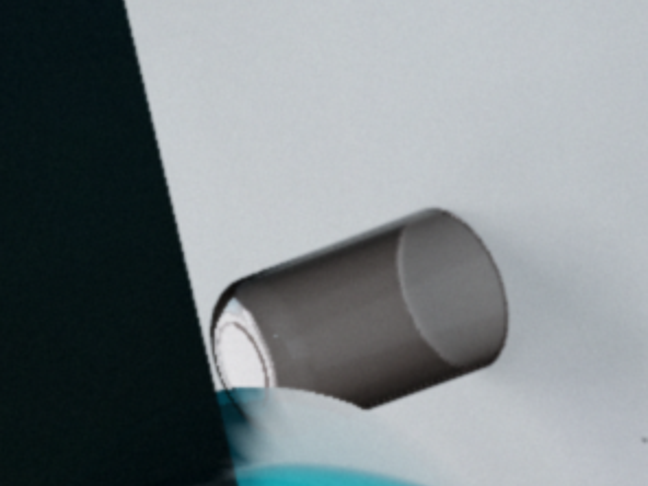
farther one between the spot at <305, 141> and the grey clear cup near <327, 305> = spot at <305, 141>
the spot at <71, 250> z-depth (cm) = 188.7
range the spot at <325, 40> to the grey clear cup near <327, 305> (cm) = 14.3
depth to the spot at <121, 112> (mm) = 1911
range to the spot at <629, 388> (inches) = 19.6
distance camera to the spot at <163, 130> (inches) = 29.3
